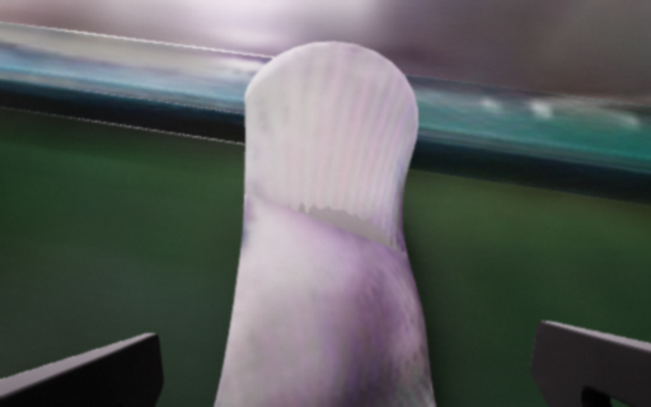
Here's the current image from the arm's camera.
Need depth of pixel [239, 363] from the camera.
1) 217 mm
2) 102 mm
2
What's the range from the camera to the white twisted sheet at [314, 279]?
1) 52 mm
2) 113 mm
2
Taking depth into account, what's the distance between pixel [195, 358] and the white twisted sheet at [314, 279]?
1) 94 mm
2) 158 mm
1
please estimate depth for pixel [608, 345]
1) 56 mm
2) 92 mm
1
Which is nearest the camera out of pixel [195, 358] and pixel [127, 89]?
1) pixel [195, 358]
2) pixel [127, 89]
1
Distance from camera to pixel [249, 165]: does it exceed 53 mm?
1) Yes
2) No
1
